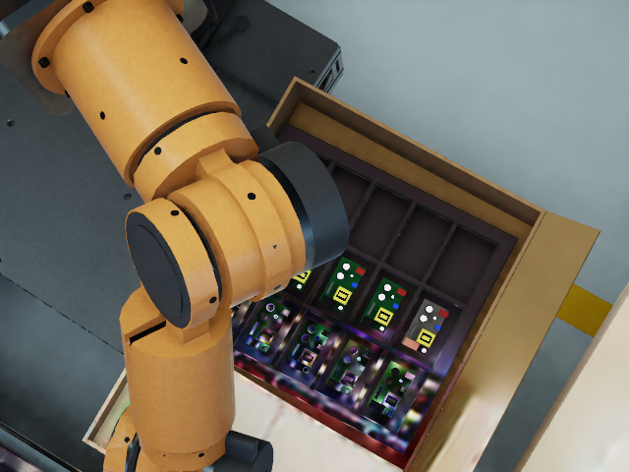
What distance separates the circuit board at pixel (x=383, y=393) from the camera? (Unit: feet) Number only.
6.9

How far are pixel (x=367, y=265) and the circuit board at pixel (x=383, y=393) from each other? (Unit: feet) Number only.
0.6

From where the camera sits, does pixel (x=190, y=444) lie nearer than pixel (x=142, y=201)? (Y/N)
Y

